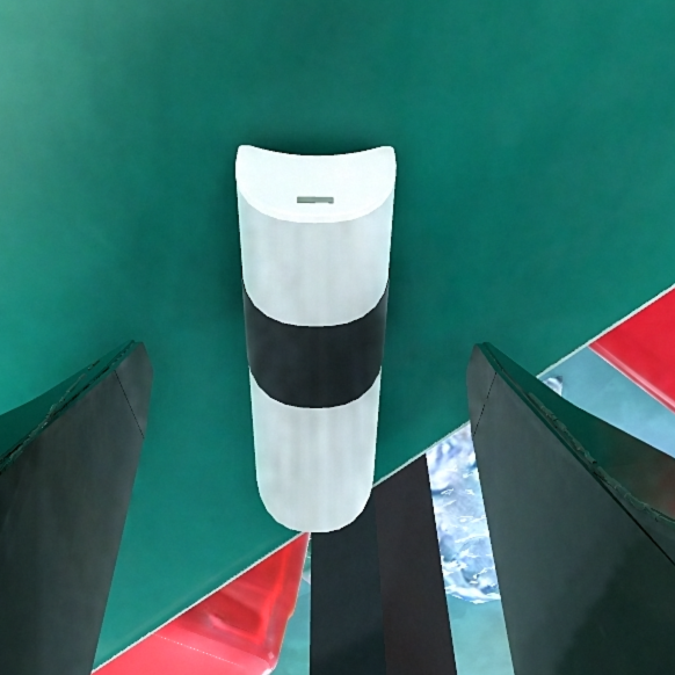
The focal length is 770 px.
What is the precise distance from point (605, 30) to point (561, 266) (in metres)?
0.045

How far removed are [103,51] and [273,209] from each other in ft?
0.127

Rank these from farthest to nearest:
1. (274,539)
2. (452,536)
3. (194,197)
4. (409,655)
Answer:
(452,536), (409,655), (274,539), (194,197)

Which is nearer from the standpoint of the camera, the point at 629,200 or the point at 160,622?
the point at 629,200

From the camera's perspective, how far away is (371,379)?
14.1cm

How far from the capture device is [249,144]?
131 mm

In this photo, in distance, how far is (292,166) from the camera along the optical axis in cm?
12.4

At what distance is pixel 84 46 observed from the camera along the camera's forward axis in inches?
4.69

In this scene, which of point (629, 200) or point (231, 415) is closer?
point (629, 200)

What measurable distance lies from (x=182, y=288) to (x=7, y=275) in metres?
0.034

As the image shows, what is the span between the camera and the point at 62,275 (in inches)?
5.82

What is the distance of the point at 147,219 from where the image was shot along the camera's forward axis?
0.140 metres

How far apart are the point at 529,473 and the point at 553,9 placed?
7.0 centimetres

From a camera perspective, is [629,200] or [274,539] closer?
[629,200]

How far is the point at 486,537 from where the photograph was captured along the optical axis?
54.52 inches

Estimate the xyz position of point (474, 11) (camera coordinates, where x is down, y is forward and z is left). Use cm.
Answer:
(-5.0, 11.7, -2.1)

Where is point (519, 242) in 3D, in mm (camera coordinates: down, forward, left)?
(-18, 145, -34)

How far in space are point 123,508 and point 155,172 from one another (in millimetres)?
60

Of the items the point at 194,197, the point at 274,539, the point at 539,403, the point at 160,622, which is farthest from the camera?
the point at 160,622

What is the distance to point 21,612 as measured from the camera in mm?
96

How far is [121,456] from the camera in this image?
0.133 meters

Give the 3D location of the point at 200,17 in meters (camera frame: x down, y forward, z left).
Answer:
(-0.050, 0.117, 0.021)

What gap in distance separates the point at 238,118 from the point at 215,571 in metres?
0.133
